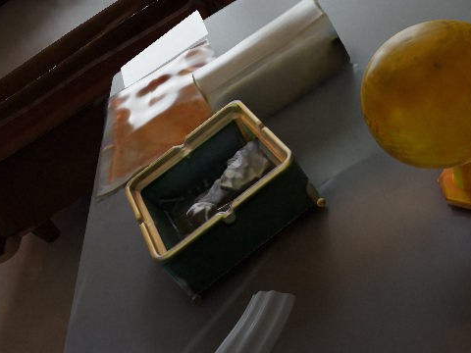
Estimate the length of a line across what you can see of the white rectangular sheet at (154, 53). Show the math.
True size ~ 12.3 cm
Endpoints: (122, 76), (203, 21)
Size in pixels = sqrt((203 - 122)**2 + (76 - 21)**2) = 98 px
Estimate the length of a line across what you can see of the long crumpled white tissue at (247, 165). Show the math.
True size ~ 4.1 cm
Endpoints: (220, 187), (264, 153)
Size in pixels = sqrt((264 - 220)**2 + (187 - 153)**2) = 56 px
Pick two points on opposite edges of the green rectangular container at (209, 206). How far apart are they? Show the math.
True size ~ 11.5 cm
Endpoints: (150, 252), (287, 146)
Size in pixels = sqrt((287 - 150)**2 + (252 - 146)**2) = 173 px
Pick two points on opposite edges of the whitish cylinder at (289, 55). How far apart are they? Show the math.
True size ~ 12.2 cm
Endpoints: (210, 108), (333, 26)
Size in pixels = sqrt((333 - 210)**2 + (108 - 26)**2) = 148 px
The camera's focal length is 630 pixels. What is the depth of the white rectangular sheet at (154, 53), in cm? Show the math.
Distance from the camera = focal length * true size / size in pixels = 630 * 12.3 / 98 = 79.1 cm
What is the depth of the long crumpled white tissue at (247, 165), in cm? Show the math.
Distance from the camera = focal length * true size / size in pixels = 630 * 4.1 / 56 = 46.1 cm
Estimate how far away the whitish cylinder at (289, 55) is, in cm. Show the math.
Distance from the camera = focal length * true size / size in pixels = 630 * 12.2 / 148 = 51.9 cm
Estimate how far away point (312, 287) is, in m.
0.386
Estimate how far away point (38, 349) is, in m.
1.294
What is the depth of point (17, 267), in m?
1.589
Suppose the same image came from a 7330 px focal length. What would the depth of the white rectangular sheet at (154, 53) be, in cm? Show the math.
Distance from the camera = focal length * true size / size in pixels = 7330 * 12.3 / 98 = 920.0 cm
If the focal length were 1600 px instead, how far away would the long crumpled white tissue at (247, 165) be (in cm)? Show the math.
Distance from the camera = focal length * true size / size in pixels = 1600 * 4.1 / 56 = 117.1 cm
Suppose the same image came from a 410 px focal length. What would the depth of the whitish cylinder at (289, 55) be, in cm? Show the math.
Distance from the camera = focal length * true size / size in pixels = 410 * 12.2 / 148 = 33.8 cm
